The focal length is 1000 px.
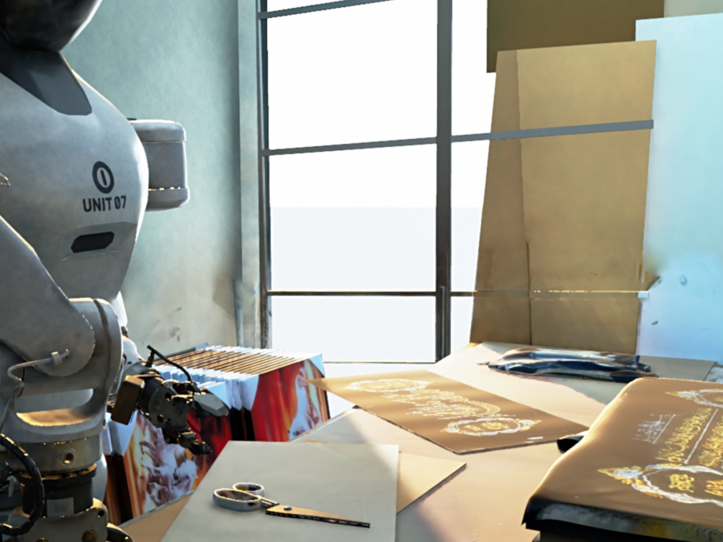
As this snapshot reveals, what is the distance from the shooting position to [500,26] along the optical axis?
2.54 m

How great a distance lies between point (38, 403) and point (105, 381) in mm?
401

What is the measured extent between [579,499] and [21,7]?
76.7 centimetres

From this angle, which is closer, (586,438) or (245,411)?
(586,438)

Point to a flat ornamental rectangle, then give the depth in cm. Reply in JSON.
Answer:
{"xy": [462, 428], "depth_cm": 168.7}

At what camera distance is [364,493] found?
1.33m

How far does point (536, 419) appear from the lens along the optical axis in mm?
1752

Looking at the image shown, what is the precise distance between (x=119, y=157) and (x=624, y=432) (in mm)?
650

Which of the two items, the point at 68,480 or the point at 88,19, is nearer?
the point at 68,480

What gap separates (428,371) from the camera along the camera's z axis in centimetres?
216.9

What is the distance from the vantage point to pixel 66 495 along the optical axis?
783mm

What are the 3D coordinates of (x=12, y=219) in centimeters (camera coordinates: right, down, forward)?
(-37.0, -5.4, 105.1)

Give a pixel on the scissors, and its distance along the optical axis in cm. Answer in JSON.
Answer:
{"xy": [255, 499], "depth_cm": 126.3}

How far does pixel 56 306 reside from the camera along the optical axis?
0.75 meters

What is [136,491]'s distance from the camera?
1882 mm

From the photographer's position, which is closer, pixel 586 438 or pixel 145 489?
pixel 586 438

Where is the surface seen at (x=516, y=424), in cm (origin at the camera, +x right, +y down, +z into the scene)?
(26.7, 26.4, 171.9)

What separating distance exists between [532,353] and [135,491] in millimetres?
929

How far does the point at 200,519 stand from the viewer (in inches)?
47.99
